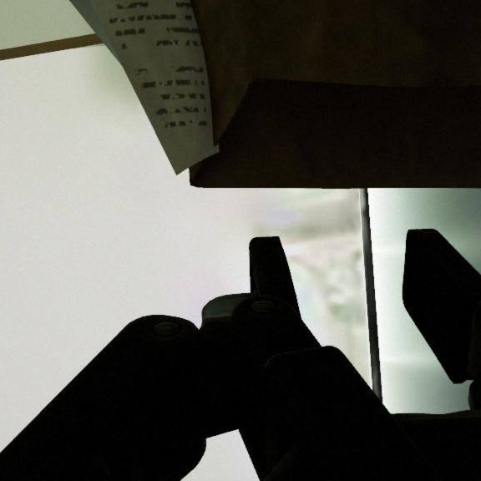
Q1. how far do I still have to push forward to be even with the point at (476, 135)
I need it in millimetres. Leave out the unit.
A1. 126

Q2. how far up or down should you move the gripper, in its own frame, to line up on the point at (476, 135), in millimetres? Leave out the unit. Count up as positive.
A2. +4

Q3. Would the point at (301, 22) remain out ahead of the end effector after it moves 50mm forward?
A3. Yes.

Q4. Is the point at (476, 135) sitting left or right of the fingertips?
A4. right

Q5. Where does the point at (301, 22) lie vertically with respect to the gripper's line of approach, according to the wrist camera, in millimetres? Leave out the unit. Use signs: + is up.
A5. +54

